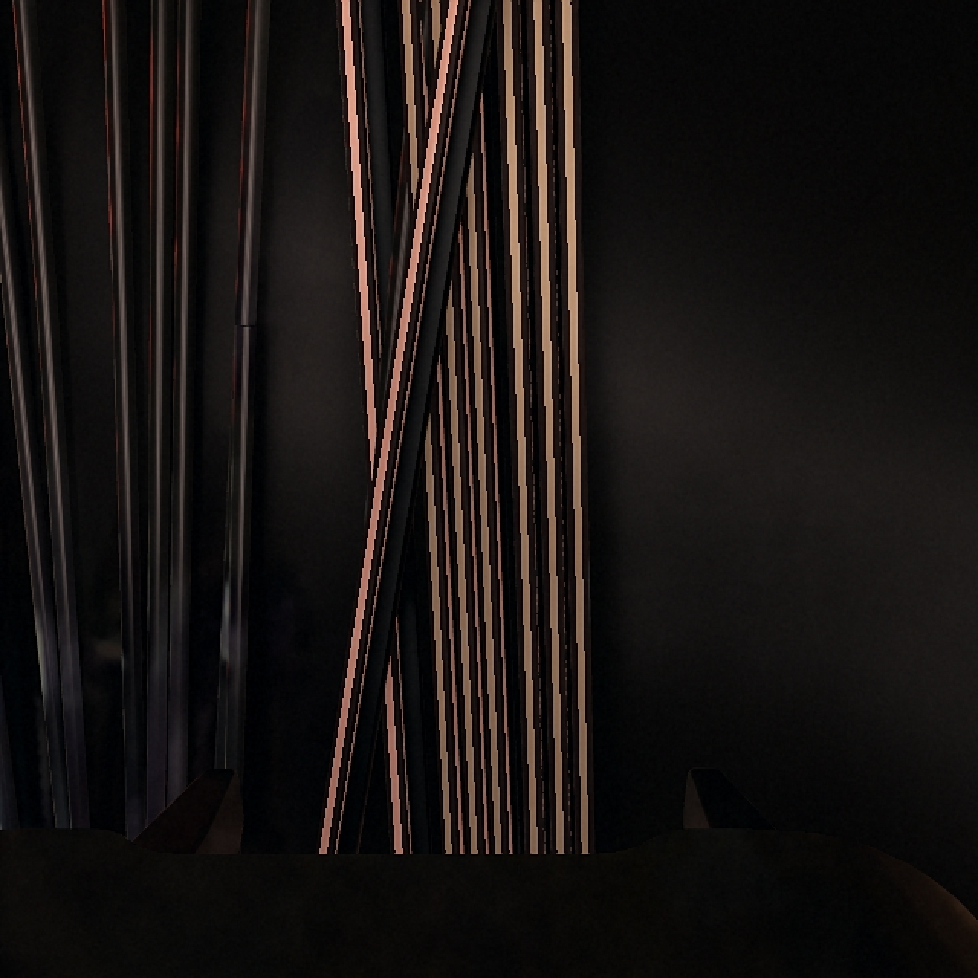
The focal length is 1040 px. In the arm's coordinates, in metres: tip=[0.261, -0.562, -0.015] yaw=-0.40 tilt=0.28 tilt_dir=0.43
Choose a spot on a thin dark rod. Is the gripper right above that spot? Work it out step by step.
Thin dark rod: at (359, 130)
Where the gripper would land: (422, 668)
Offset right in the picture ≈ -0.008 m
Offset up in the picture ≈ 0.092 m
Picture right, in the arm's axes = (cos(yaw), sin(yaw)) = (cos(-0.40), sin(-0.40)) = (0.921, -0.389)
Picture up, in the arm's axes = (-sin(yaw), cos(yaw)) = (0.389, 0.921)
Move = offset right × picture right + offset up × picture up = -0.008 × (0.921, -0.389) + 0.092 × (0.389, 0.921) = (0.028, 0.088) m
Goal = tip + move = (0.261, -0.562) + (0.028, 0.088) = (0.289, -0.474) m
Length of the move = √(0.028² + 0.088²) = 0.092 m
Lined up (within 0.02 m)? 0.092 ≥ 0.02, so no
